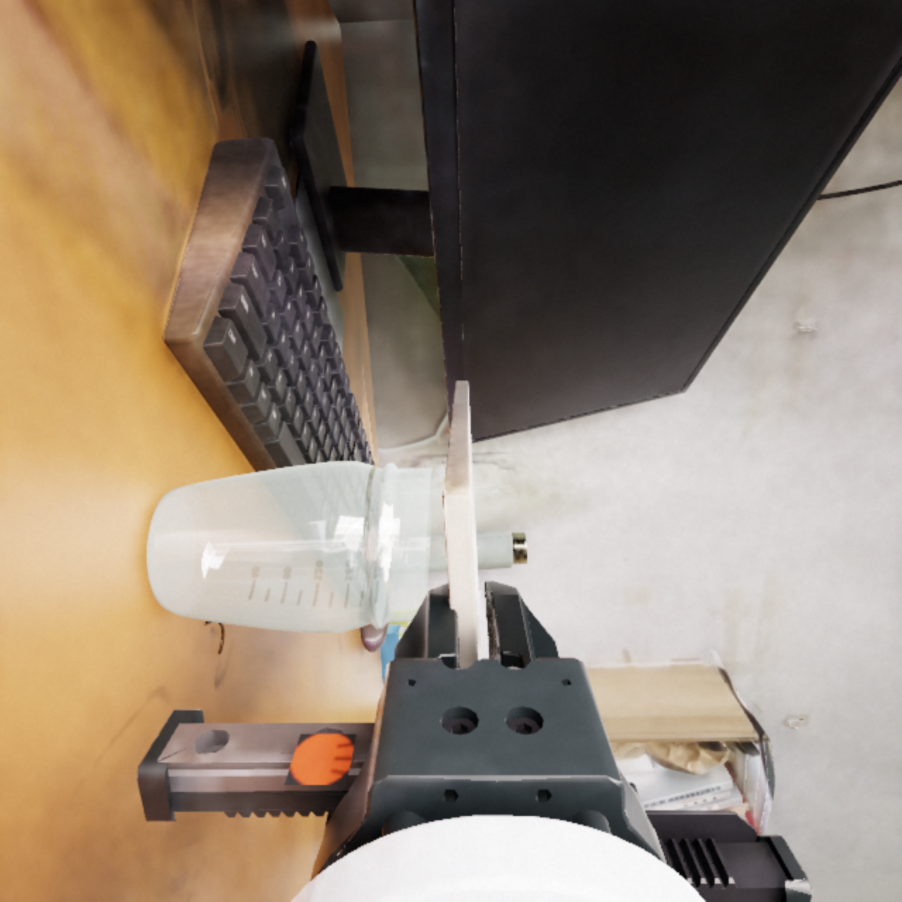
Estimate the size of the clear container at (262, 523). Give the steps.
Actual size ~ 10.6 cm
Opposite edges: (146, 546), (429, 546)
Apparent size = 429 - 146 = 283 px
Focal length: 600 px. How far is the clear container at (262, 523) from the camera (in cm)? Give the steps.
Distance = focal length * actual size / apparent size = 600 * 10.6 / 283 = 22.5 cm
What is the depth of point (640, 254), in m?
0.50
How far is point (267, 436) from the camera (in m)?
0.32
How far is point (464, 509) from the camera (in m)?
0.15
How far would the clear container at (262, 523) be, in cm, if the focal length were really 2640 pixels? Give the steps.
Distance = focal length * actual size / apparent size = 2640 * 10.6 / 283 = 98.9 cm
